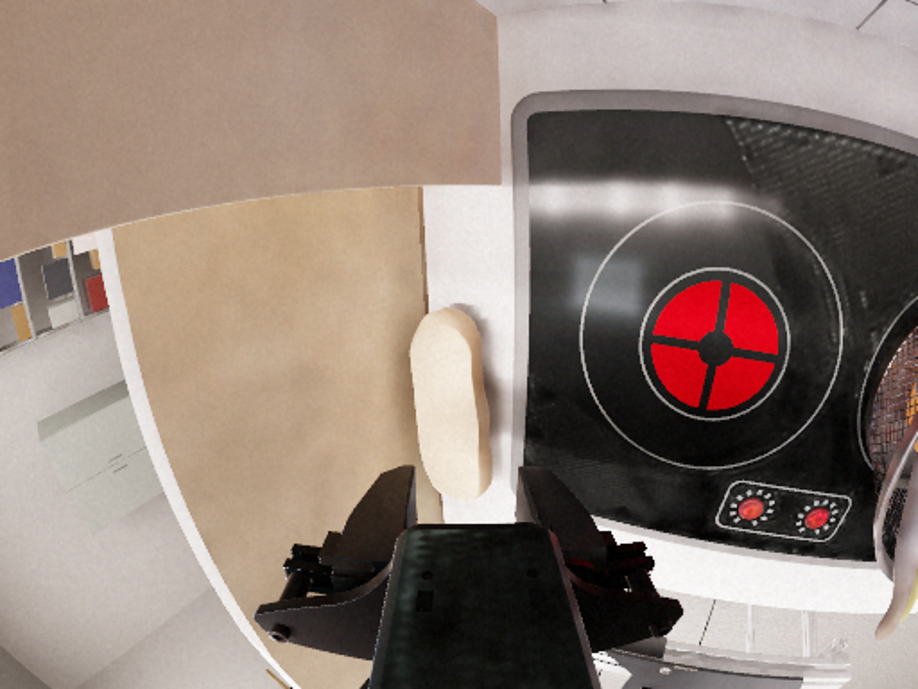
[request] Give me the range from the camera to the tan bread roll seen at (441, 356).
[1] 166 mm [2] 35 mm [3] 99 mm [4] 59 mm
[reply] [1] 166 mm
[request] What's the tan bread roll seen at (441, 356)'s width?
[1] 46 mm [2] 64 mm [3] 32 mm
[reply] [3] 32 mm
